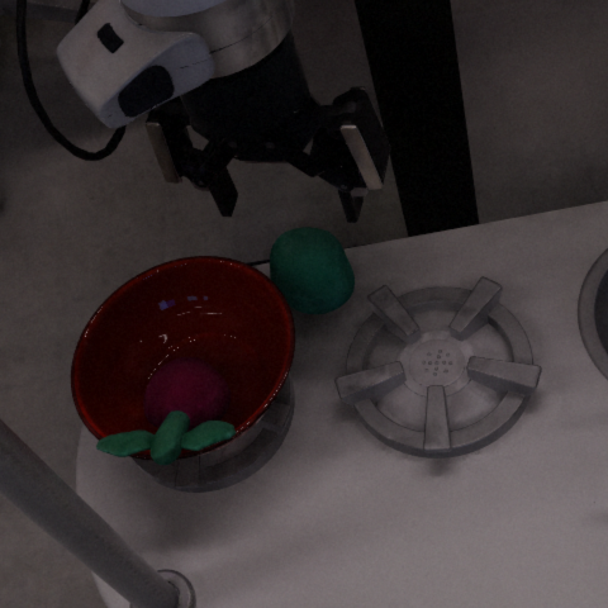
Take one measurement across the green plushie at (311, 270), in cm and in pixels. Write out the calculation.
Real span: about 6.9 cm
Endpoints: (286, 231), (337, 309)
Span in pixels = sqrt((337 - 286)^2 + (309 - 231)^2) = 93 px
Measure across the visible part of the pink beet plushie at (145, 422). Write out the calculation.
Real span: about 9.4 cm
Endpoints: (96, 443), (229, 387)
Span in pixels = sqrt((229 - 96)^2 + (443 - 387)^2) = 144 px
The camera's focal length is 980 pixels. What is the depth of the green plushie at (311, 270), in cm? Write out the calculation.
Depth = focal length * real span / span in pixels = 980 * 6.9 / 93 = 72.7 cm
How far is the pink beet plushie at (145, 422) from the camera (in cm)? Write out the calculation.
Depth = focal length * real span / span in pixels = 980 * 9.4 / 144 = 64.0 cm
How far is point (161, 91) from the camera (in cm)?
51.2
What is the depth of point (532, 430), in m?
0.650
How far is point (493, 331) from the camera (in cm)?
69.5
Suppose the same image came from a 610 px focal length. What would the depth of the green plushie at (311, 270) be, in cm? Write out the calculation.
Depth = focal length * real span / span in pixels = 610 * 6.9 / 93 = 45.3 cm
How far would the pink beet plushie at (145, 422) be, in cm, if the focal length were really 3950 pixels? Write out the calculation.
Depth = focal length * real span / span in pixels = 3950 * 9.4 / 144 = 257.8 cm
